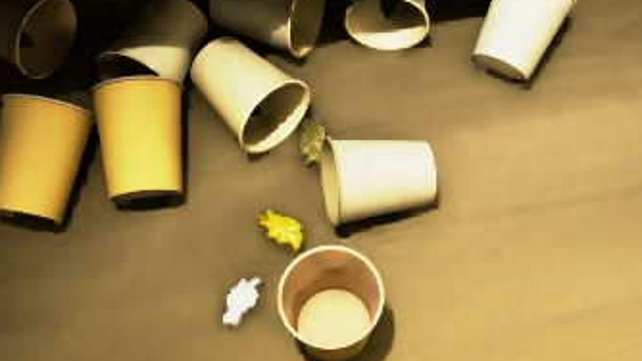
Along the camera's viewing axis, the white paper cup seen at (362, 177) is 34.3 in out.
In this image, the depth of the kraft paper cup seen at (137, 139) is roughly 35.1 in.
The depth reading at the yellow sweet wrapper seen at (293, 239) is 35.8 in.
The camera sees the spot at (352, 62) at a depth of 38.6 in.
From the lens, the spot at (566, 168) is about 36.8 in away.
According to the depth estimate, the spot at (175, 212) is 36.8 in from the camera.
